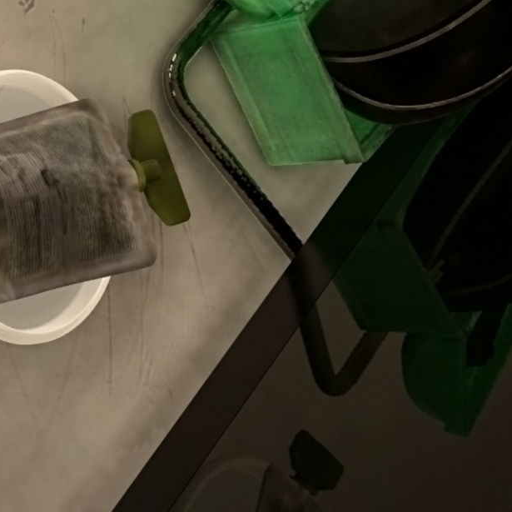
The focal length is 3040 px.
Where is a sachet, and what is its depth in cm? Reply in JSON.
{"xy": [36, 225], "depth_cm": 127.5}
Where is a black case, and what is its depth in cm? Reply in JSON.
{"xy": [422, 19], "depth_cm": 137.8}
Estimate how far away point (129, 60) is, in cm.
138.9
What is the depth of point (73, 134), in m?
1.320
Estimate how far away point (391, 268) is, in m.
1.360
